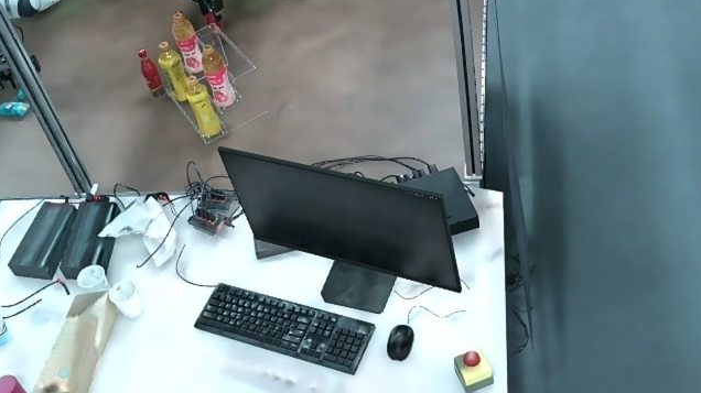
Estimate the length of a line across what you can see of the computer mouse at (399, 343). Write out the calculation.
Actual size ≈ 9.1 cm
Endpoints: (395, 361), (405, 324)
Apparent size = sqrt((405 - 395)^2 + (361 - 324)^2) = 38 px
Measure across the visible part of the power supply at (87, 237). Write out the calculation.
Actual size ≈ 13.2 cm
Endpoints: (70, 232), (114, 246)
Apparent size = sqrt((114 - 70)^2 + (246 - 232)^2) = 46 px
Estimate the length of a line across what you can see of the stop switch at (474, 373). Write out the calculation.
Actual size ≈ 9.1 cm
Endpoints: (466, 352), (480, 388)
Apparent size = sqrt((480 - 466)^2 + (388 - 352)^2) = 39 px
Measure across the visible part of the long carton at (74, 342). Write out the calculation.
Actual size ≈ 12.4 cm
Endpoints: (57, 335), (102, 355)
Apparent size = sqrt((102 - 57)^2 + (355 - 335)^2) = 49 px
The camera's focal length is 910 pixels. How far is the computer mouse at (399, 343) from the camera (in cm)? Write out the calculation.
Depth = focal length * actual size / apparent size = 910 * 9.1 / 38 = 217.9 cm
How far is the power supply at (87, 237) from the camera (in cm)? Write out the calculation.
Depth = focal length * actual size / apparent size = 910 * 13.2 / 46 = 261.1 cm
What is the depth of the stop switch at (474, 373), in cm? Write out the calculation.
Depth = focal length * actual size / apparent size = 910 * 9.1 / 39 = 212.3 cm
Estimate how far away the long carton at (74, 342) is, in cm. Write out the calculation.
Depth = focal length * actual size / apparent size = 910 * 12.4 / 49 = 230.3 cm
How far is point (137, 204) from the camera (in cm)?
260.4
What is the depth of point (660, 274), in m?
2.978
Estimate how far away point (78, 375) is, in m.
2.215
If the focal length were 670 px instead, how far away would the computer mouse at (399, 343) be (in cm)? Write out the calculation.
Depth = focal length * actual size / apparent size = 670 * 9.1 / 38 = 160.4 cm
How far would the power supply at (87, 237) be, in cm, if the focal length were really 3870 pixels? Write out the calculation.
Depth = focal length * actual size / apparent size = 3870 * 13.2 / 46 = 1110.5 cm
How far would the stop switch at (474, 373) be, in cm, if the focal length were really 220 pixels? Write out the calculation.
Depth = focal length * actual size / apparent size = 220 * 9.1 / 39 = 51.3 cm
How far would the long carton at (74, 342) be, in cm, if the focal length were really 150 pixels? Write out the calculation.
Depth = focal length * actual size / apparent size = 150 * 12.4 / 49 = 38.0 cm
